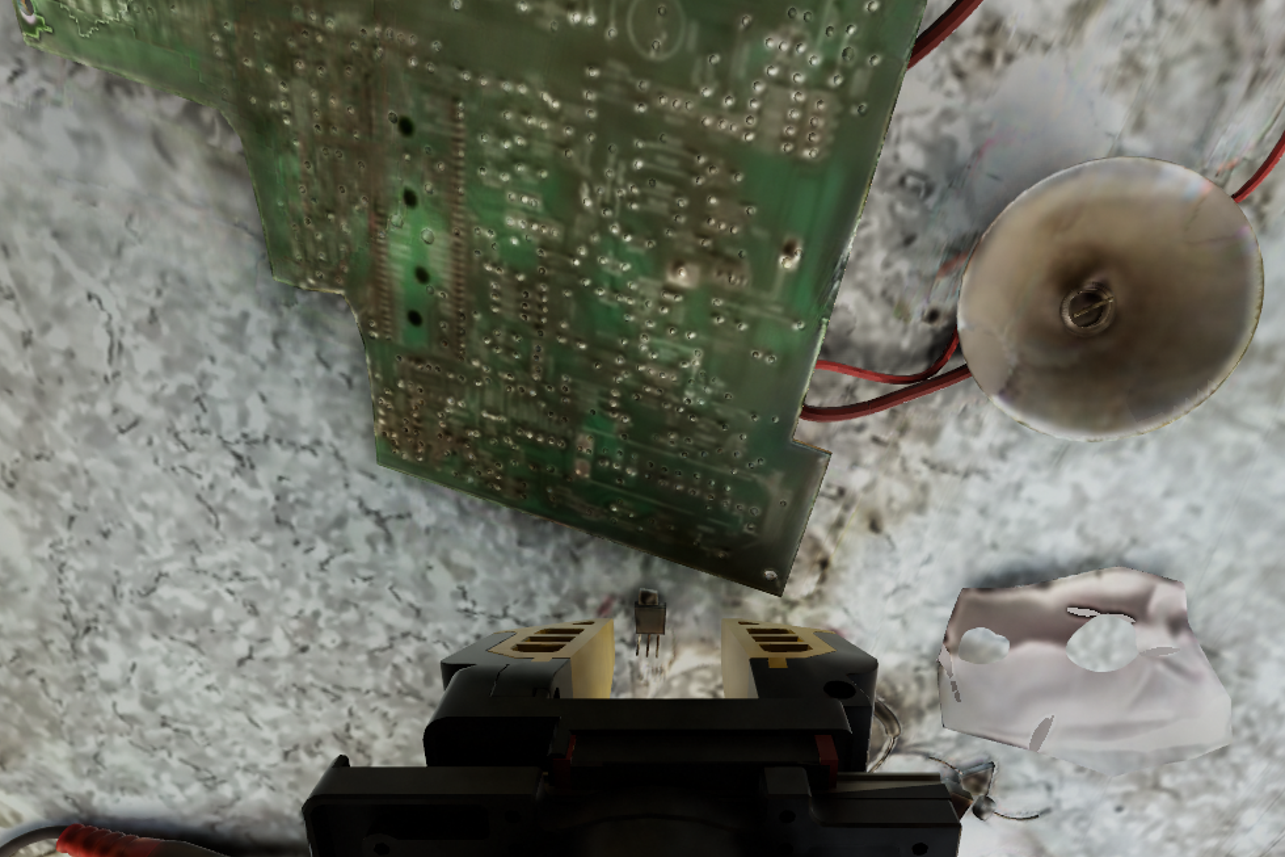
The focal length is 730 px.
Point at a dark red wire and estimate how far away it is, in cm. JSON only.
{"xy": [839, 416], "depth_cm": 18.2}
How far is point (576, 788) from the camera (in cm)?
11.4
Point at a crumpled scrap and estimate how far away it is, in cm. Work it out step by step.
Pixel: (1170, 689)
Edge pixels: (939, 696), (1206, 658)
Apparent size = sqrt((1206 - 939)^2 + (696 - 658)^2) = 270 px
Actual size ≈ 8.0 cm
Depth = focal length * actual size / apparent size = 730 * 8.0 / 270 = 21.6 cm
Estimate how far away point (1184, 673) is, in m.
0.221
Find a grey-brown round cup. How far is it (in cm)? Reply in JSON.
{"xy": [1048, 313], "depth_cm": 17.2}
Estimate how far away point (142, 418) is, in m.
0.195
